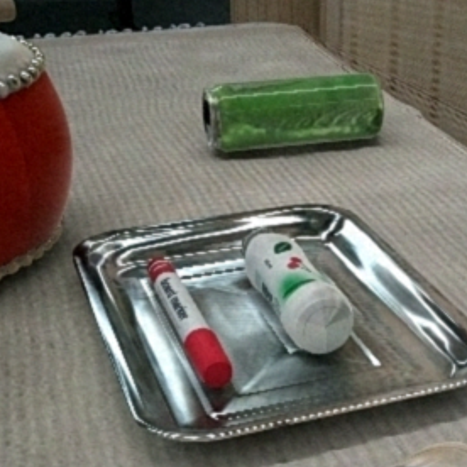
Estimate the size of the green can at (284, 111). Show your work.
True span ≈ 15.2 cm
Opposite edges: (203, 119), (383, 103)
Apparent span = √((383 − 203)² + (119 − 103)²) = 181 px
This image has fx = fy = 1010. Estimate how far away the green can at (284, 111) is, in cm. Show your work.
Distance from the camera = focal length × true span ÷ apparent span = 1010 × 15.2 ÷ 181 = 84.8 cm
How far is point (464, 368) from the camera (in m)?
0.525
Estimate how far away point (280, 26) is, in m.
1.310
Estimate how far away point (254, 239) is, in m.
0.609
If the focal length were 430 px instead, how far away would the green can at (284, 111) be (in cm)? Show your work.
Distance from the camera = focal length × true span ÷ apparent span = 430 × 15.2 ÷ 181 = 36.1 cm
